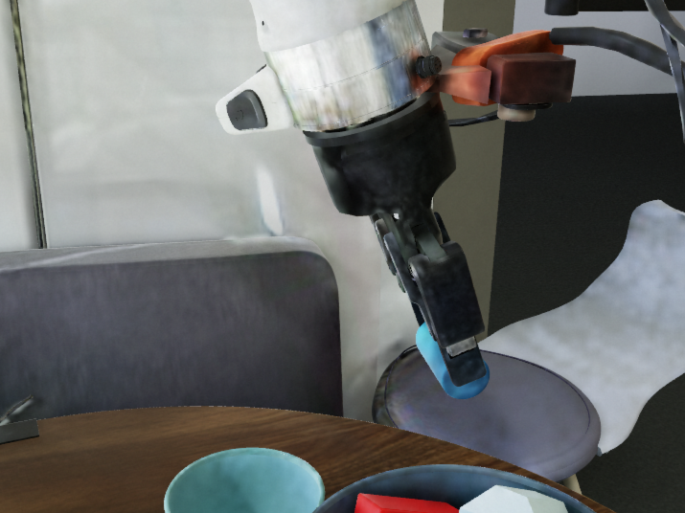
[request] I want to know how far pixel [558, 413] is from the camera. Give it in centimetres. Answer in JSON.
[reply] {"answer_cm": 185}
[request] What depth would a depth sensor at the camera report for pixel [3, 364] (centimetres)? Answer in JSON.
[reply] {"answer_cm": 162}
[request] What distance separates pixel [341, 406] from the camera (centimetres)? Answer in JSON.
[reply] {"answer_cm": 180}
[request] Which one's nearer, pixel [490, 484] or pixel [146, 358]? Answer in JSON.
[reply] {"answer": "pixel [490, 484]"}
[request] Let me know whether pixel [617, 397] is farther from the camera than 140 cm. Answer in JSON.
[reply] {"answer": true}
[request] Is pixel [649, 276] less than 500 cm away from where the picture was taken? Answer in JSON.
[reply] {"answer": true}
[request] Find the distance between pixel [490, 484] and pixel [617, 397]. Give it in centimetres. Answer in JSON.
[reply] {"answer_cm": 156}
